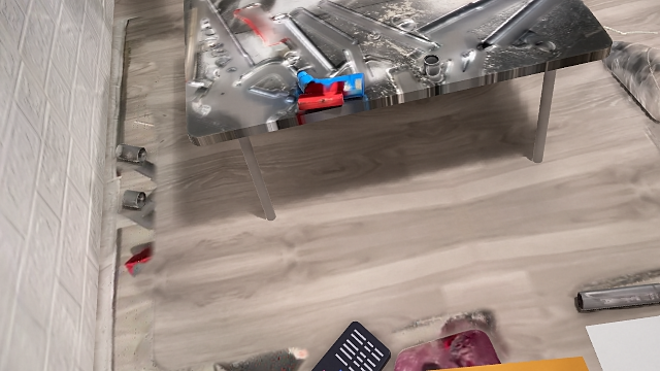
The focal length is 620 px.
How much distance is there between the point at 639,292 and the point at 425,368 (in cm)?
30.0

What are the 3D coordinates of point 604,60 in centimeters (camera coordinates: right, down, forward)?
(50.5, -23.0, 114.4)

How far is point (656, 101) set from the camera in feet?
3.354

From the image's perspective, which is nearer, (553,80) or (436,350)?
(436,350)

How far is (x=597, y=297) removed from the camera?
0.820 m

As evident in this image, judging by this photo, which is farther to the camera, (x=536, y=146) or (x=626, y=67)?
(x=626, y=67)

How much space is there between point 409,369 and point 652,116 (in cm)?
61.0

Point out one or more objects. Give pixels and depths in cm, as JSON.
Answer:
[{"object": "blue pipe fitting", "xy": [334, 90], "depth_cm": 80.2}, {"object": "gray pipe", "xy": [600, 300], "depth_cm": 81.9}]

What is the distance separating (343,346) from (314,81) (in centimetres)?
35.8

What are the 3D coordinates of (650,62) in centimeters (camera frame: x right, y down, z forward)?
(54.6, -21.0, 106.0)

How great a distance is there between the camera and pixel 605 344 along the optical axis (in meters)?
0.801

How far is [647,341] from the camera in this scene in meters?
0.795

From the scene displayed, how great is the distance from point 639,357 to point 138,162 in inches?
34.25

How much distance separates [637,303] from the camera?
2.686ft

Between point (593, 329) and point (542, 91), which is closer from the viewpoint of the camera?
point (593, 329)

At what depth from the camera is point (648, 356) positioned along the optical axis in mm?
783

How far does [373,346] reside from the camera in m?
0.838

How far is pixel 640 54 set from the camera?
42.50 inches
